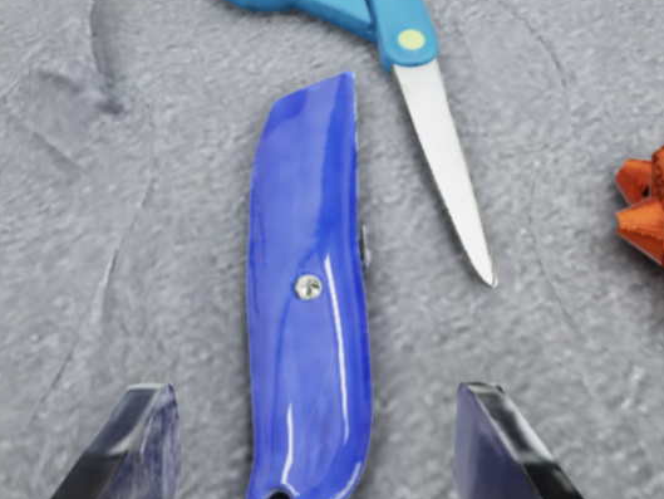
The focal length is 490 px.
Find the distance between the blue box cutter at pixel (329,357) and the camera. Measure in cm. 13 cm.
Between the surface at (165,73) and the blue box cutter at pixel (329,357), how far is it (cm)? 12 cm.
I'd like to know the distance between the surface at (498,27) and the surface at (644,196). Measure in cm. 9 cm.
Distance of the surface at (517,363) from the lens (cm)? 14 cm.
Give the depth of the surface at (265,224) relative to the camera. Measure in cm. 15 cm.
